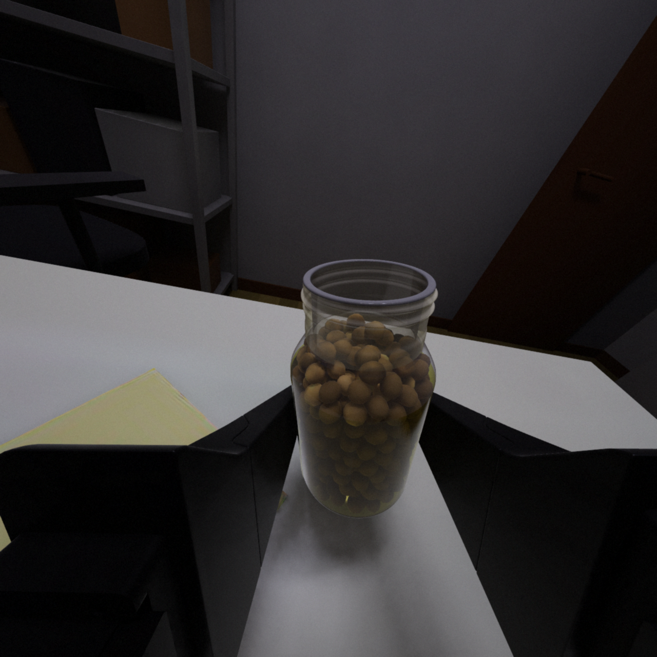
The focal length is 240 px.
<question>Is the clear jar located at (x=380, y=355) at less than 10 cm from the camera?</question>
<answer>Yep.</answer>
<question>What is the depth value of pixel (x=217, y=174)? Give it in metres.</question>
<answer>1.070 m.</answer>
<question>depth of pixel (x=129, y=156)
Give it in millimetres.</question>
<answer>809 mm.</answer>
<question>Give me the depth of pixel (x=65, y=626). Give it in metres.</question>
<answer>0.031 m.</answer>
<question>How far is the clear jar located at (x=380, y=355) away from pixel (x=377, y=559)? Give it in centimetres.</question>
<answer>11.6 cm.</answer>
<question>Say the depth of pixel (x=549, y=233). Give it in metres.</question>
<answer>1.289 m.</answer>
